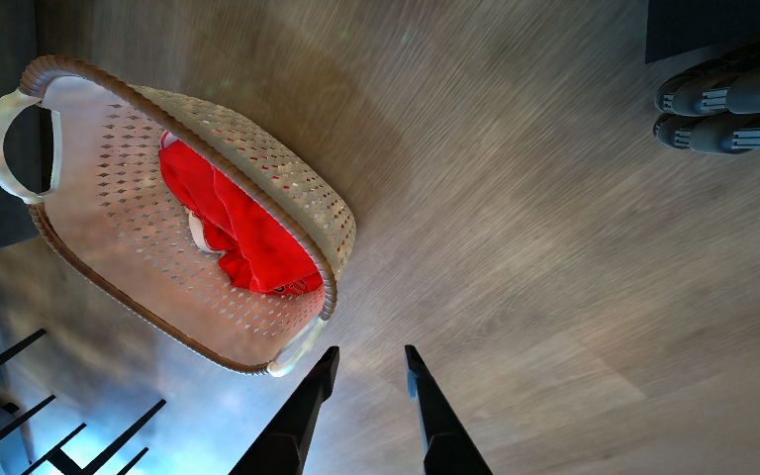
- Which one is less far from the gripper tips: the surface at (x=314, y=163) or the laundry basket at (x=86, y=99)?
= surface at (x=314, y=163)
- How deep is the surface at (x=641, y=285) relative to the fingertips, in the gripper's pointing direction in centimeters? Leave out the unit.
= 14.7
- To get my fingers lined up with the surface at (x=641, y=285), which way and how far do I move sideways in centimeters?
= 32.9 right
- Are my fingertips within 15 centimeters of the surface at (x=199, y=132)? Write 1 for yes and 0 for no.
= 0
